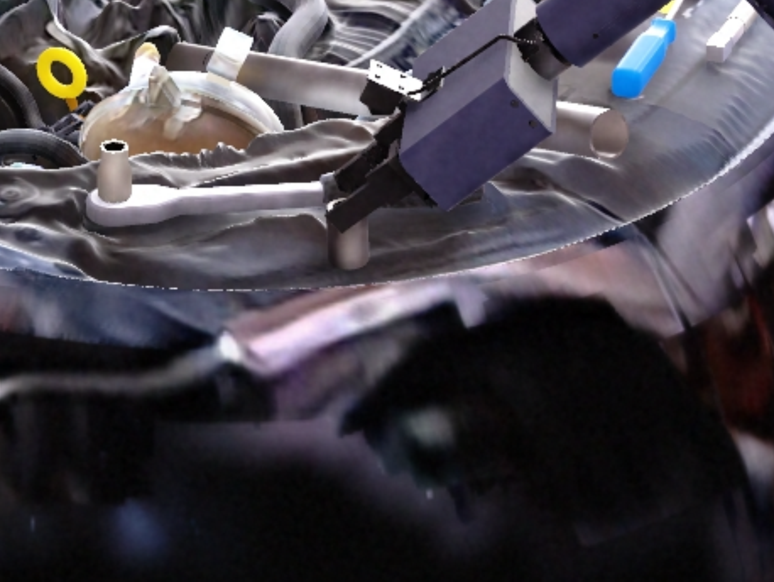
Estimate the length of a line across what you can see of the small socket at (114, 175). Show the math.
Real size ≈ 3.9 cm
Edge pixels: (114, 140), (114, 202)
Apparent size = 202 - 140 = 62 px
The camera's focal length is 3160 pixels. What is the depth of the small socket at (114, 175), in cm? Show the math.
Depth = focal length * real size / apparent size = 3160 * 3.9 / 62 = 198.8 cm
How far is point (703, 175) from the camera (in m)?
2.146
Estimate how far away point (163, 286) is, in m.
1.967
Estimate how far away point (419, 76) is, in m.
1.956
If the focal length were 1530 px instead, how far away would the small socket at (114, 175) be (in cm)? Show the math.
Depth = focal length * real size / apparent size = 1530 * 3.9 / 62 = 96.2 cm
